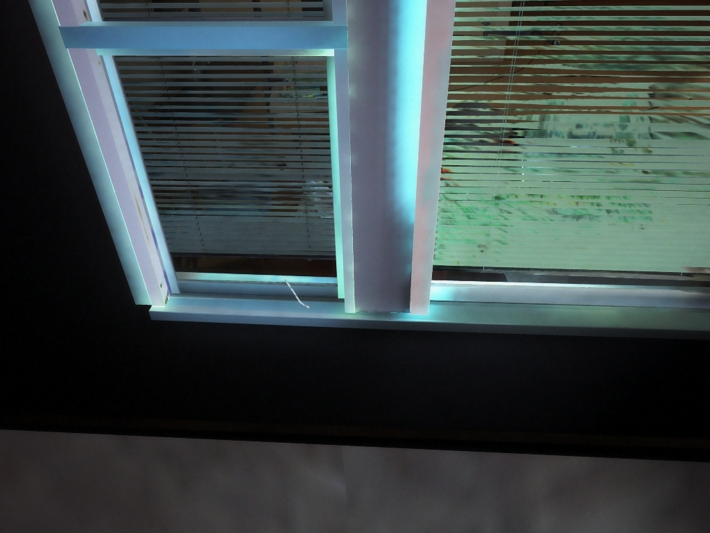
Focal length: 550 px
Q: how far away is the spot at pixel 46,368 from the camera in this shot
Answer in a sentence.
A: It's roughly 1.79 m from the lens.
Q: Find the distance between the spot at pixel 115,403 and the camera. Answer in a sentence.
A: That's 1.88 m.
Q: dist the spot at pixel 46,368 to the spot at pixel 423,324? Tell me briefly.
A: About 1.24 m.
